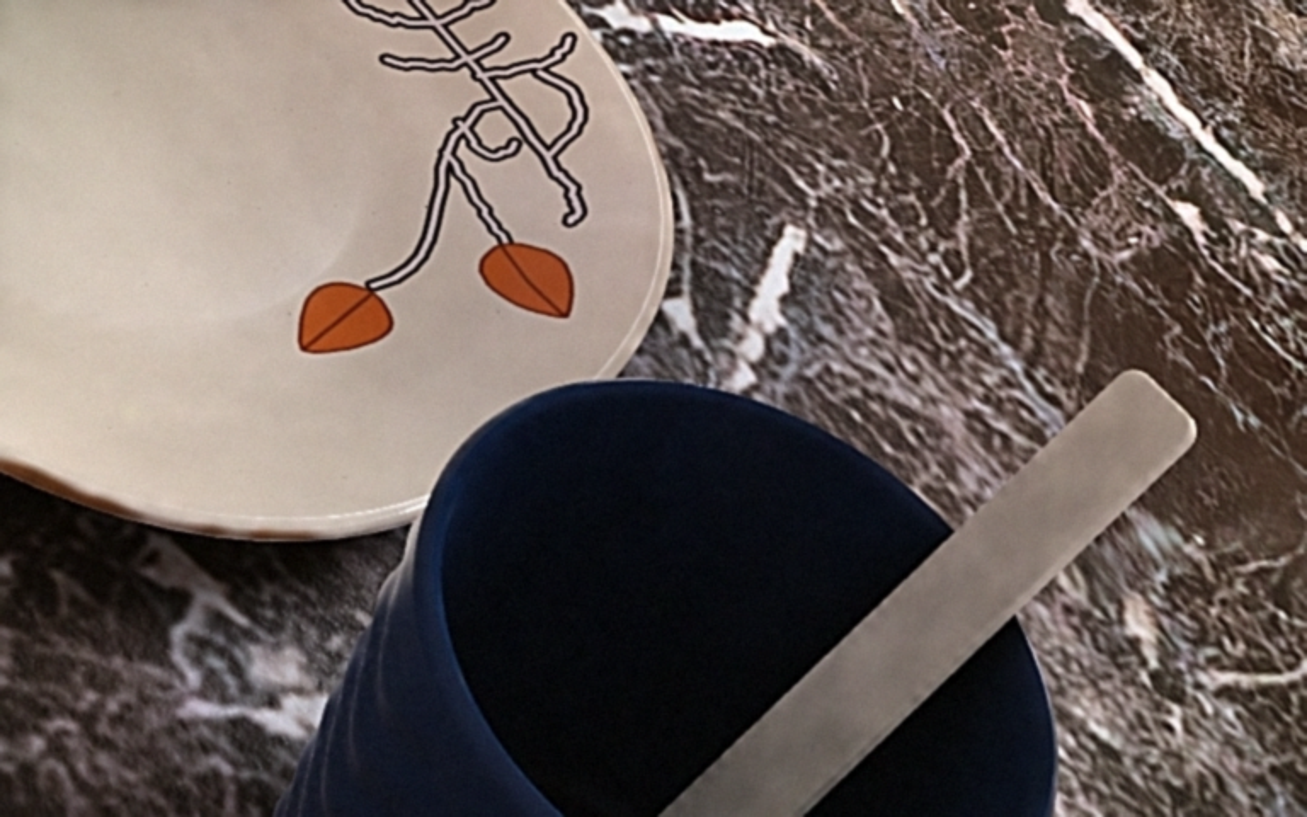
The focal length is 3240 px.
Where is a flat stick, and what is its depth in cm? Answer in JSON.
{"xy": [780, 783], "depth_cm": 43.4}
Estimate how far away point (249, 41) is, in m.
0.57
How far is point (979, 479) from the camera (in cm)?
58.8
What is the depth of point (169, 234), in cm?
53.1
